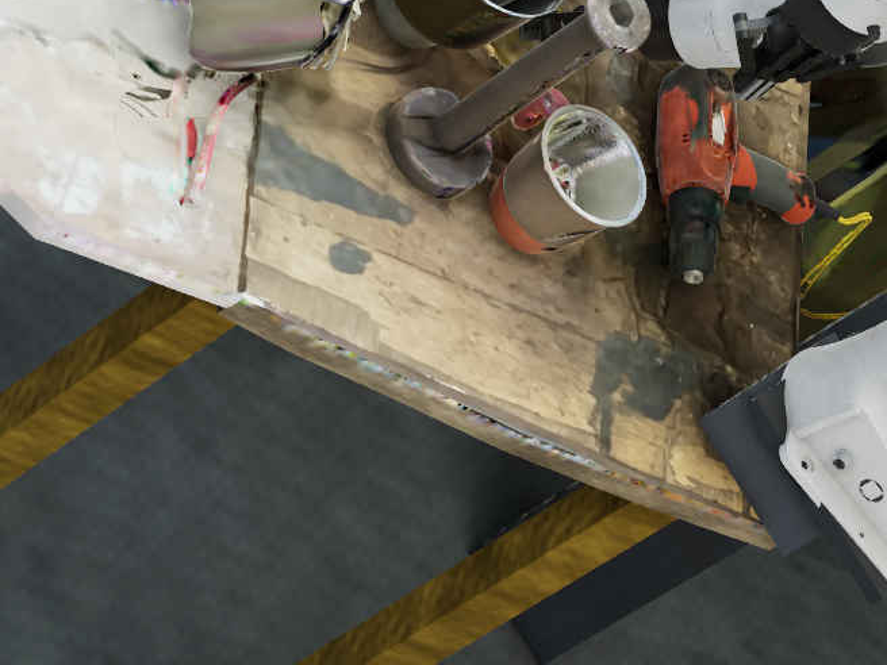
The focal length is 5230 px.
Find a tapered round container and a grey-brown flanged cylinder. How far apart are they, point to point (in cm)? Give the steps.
Tapered round container: at (611, 175), depth ≈ 449.7 cm
Grey-brown flanged cylinder: at (425, 153), depth ≈ 443.4 cm
Offset across the image ≈ 15.8 cm
Depth offset = 449.7 − 443.4 = 6.3 cm
Distance = √(offset across the image² + depth offset²) = √(15.8² + 6.3²) = 17.0 cm
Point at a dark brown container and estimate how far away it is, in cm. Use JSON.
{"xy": [425, 3], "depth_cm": 442.9}
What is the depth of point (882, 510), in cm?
447.1
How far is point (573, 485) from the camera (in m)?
5.271
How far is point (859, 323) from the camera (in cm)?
499.2
